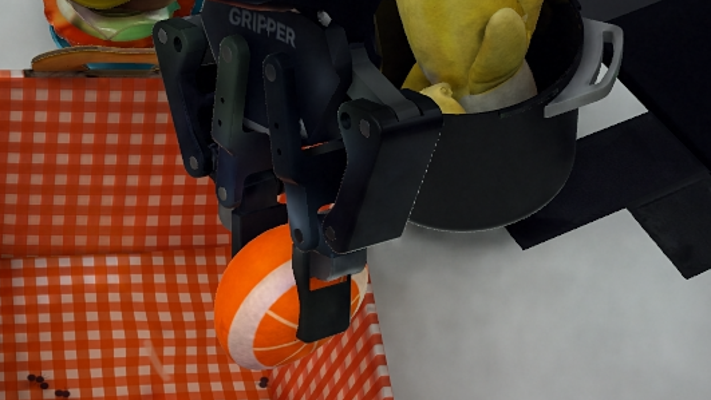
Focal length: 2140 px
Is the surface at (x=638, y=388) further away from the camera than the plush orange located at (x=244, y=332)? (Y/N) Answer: Y
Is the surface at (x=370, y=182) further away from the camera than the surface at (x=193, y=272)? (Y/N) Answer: N
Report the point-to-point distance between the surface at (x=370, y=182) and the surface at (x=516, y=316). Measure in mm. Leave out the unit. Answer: 295
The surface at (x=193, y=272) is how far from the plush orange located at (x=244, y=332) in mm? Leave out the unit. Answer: 220
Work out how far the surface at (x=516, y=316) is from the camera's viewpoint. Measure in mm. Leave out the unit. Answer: 975
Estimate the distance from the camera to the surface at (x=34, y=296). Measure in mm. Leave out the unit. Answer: 945
